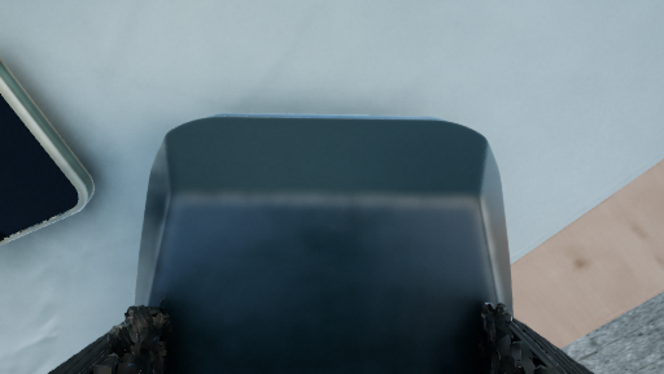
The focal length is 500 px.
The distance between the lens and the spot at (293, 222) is 9.7cm.
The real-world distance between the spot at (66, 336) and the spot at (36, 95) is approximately 11.0cm.
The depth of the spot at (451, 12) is 15.2cm.
